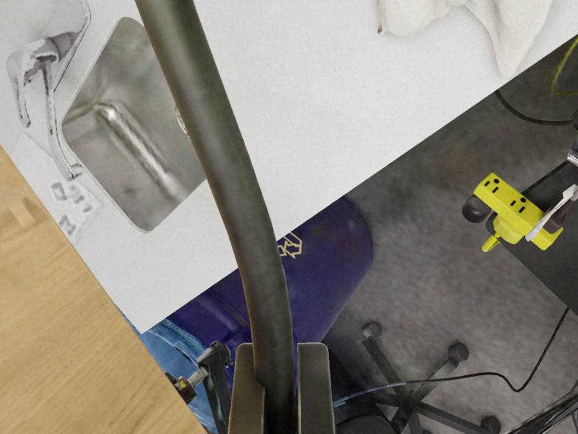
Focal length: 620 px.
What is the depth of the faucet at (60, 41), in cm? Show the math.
Physical size ~ 6.1 cm
Edge pixels: (42, 33), (75, 49)
Apparent size = sqrt((75 - 42)**2 + (49 - 33)**2) = 37 px
Distance = focal length * physical size / apparent size = 620 * 6.1 / 37 = 102.2 cm
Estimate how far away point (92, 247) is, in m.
1.318
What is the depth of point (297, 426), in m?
0.122
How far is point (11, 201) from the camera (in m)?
0.306
